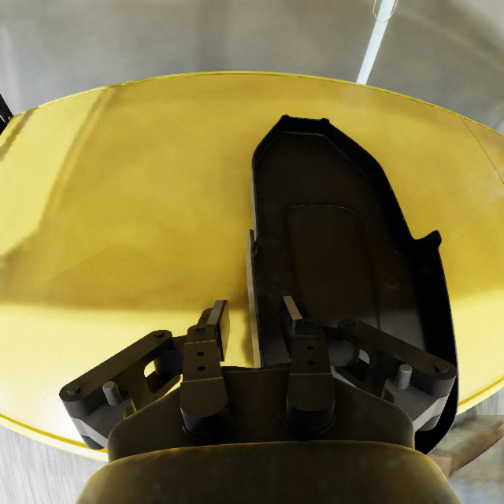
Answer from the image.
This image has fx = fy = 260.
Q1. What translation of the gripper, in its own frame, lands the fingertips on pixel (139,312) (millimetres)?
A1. Left by 87 millimetres, down by 13 millimetres, forward by 31 millimetres.

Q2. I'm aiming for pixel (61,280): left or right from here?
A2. Left.

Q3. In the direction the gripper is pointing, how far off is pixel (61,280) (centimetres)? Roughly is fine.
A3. 4 centimetres.

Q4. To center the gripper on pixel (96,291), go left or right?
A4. Left.

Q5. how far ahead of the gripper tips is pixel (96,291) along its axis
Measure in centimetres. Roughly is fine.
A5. 4 centimetres.

